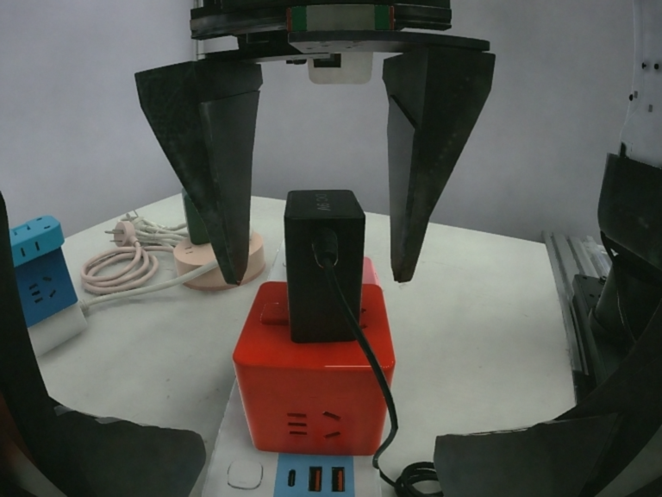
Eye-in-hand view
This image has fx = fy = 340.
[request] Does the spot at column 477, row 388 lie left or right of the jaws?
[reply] Should be right.
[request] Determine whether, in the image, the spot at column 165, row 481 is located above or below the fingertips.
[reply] The spot at column 165, row 481 appears below the fingertips in the image.
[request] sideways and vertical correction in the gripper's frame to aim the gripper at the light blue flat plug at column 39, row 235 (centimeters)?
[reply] Shift 20.6 cm left and 5.9 cm up.
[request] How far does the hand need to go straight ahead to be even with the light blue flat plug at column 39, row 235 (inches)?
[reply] Looks like 3.6 in.
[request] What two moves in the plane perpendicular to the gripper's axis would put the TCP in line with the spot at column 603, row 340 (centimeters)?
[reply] Move 22.4 cm right and 2.6 cm down.
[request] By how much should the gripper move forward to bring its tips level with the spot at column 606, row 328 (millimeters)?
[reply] 98 mm along the approach axis.
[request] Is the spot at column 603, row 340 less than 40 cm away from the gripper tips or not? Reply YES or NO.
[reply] YES
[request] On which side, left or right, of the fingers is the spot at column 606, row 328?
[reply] Right, I think.
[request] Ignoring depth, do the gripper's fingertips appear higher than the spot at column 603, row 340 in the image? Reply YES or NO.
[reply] NO.
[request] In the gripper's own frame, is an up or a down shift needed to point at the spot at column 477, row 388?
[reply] Shift down.
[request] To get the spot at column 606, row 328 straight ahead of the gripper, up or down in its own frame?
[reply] The gripper should go down.
